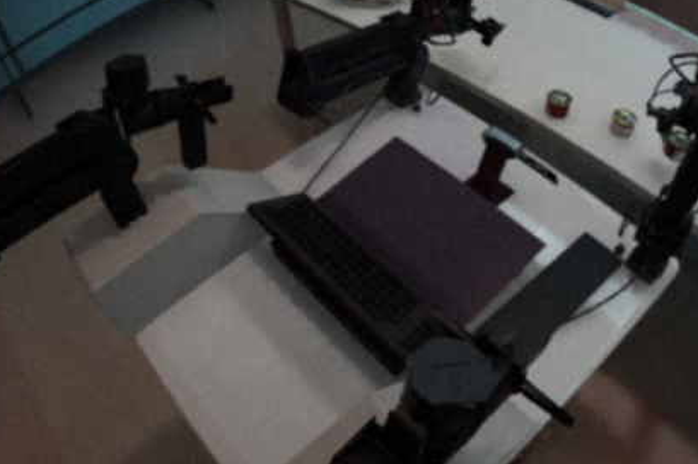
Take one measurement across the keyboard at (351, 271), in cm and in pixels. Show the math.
True span ≈ 11.0 cm
Edge pixels: (320, 303), (371, 252)
Span in pixels = √((371 − 320)² + (303 − 252)²) = 72 px
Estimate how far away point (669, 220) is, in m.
0.754
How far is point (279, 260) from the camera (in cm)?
87.7
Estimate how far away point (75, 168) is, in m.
0.640
